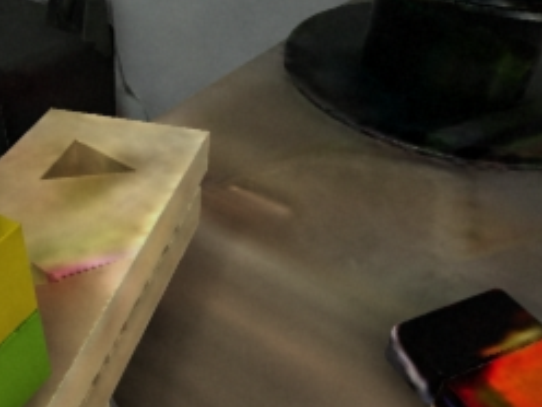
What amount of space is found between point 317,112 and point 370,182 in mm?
62

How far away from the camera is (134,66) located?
0.78 metres

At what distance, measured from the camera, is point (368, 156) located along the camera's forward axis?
291mm

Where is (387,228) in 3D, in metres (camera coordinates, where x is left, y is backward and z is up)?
(-0.046, -0.249, -0.011)

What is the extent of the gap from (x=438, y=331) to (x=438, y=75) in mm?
171

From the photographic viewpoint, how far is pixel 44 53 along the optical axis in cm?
68.1

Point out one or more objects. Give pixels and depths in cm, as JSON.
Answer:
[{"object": "filament spool", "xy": [411, 73], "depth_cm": 32.6}, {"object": "wooden board", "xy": [92, 206], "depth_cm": 15.4}]

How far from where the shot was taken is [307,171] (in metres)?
0.28

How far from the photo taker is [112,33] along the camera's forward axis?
76.7cm

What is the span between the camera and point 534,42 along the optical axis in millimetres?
316

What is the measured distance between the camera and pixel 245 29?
666 mm

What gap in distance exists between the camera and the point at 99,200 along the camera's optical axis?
15.6 centimetres

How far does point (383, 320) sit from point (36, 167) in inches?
4.88

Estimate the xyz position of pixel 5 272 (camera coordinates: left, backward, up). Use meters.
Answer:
(0.041, -0.088, -0.011)

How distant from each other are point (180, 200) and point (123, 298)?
1.64 inches
